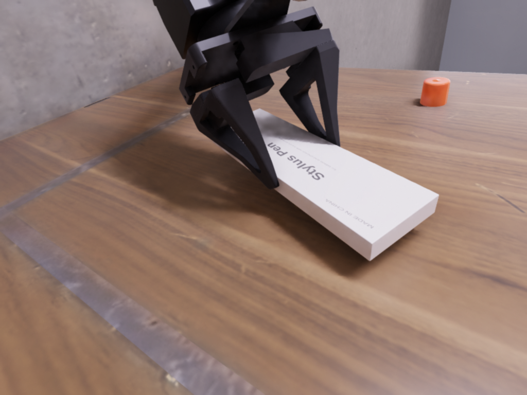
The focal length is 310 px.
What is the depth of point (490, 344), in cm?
14.4
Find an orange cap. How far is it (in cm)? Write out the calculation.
Location: (436, 97)
Opposite edges: (432, 106), (437, 77)
Span in the image = √((437 − 432)² + (106 − 77)²) = 29 px
True span ≈ 3.4 cm
Depth = focal length × true span / span in the image = 310 × 3.4 / 29 = 36.3 cm
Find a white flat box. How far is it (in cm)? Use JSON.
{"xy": [365, 188], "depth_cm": 19.9}
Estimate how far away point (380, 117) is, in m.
0.349
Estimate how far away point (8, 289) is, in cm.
21.7
